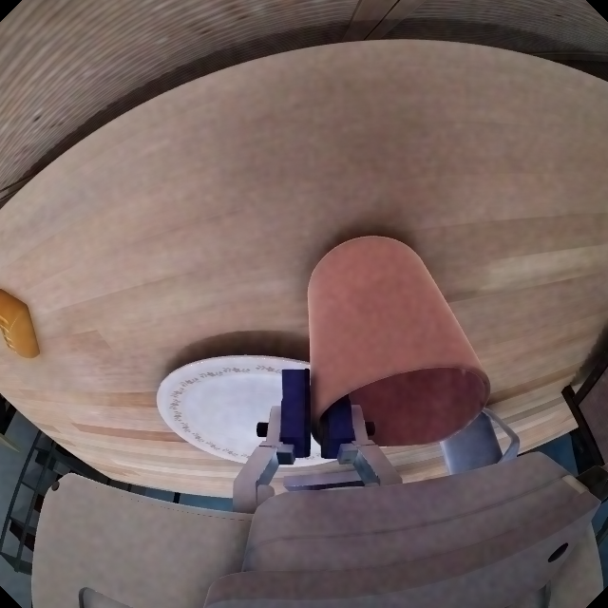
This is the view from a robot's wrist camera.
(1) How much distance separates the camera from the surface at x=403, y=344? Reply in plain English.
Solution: From the viewpoint of this photo, the surface at x=403, y=344 is 9.3 cm away.
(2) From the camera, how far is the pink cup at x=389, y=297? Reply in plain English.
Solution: The pink cup at x=389, y=297 sits 11.3 cm from the camera.
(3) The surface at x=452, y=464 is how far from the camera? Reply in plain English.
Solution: The camera sees the surface at x=452, y=464 at a depth of 29.0 cm.
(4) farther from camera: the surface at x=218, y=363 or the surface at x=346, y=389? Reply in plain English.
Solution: Looking at the surface at x=218, y=363 and the surface at x=346, y=389, the one further back is the surface at x=218, y=363.
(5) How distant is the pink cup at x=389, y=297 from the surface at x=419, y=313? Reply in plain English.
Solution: Between the surface at x=419, y=313 and the pink cup at x=389, y=297, the distance is 1.5 cm.
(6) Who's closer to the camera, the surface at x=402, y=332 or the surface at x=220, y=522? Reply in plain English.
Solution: Between the surface at x=402, y=332 and the surface at x=220, y=522, the one more in the foreground is the surface at x=220, y=522.
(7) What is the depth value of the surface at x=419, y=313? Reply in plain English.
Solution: The camera's distance to the surface at x=419, y=313 comes out to 10.4 cm.
